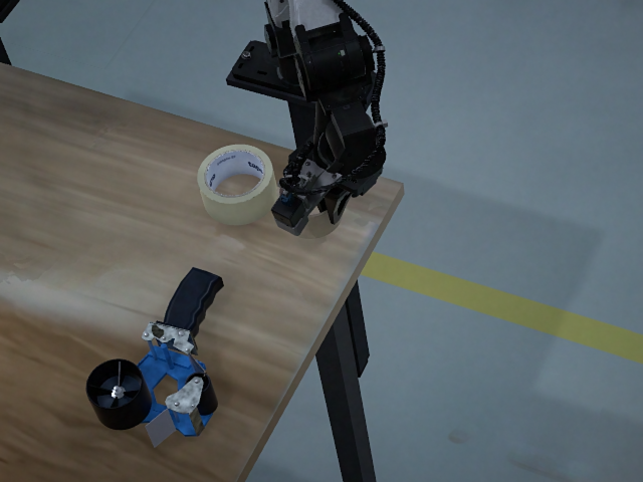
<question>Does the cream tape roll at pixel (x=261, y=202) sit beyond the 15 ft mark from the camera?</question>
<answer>no</answer>
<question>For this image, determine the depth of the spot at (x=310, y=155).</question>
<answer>5.6 ft</answer>
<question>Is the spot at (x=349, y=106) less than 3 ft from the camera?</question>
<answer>no</answer>
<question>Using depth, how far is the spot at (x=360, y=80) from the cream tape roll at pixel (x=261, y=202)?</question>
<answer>0.9 ft</answer>
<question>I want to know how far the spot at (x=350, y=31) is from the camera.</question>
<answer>5.1 ft</answer>
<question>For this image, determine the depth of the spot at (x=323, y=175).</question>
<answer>5.5 ft</answer>
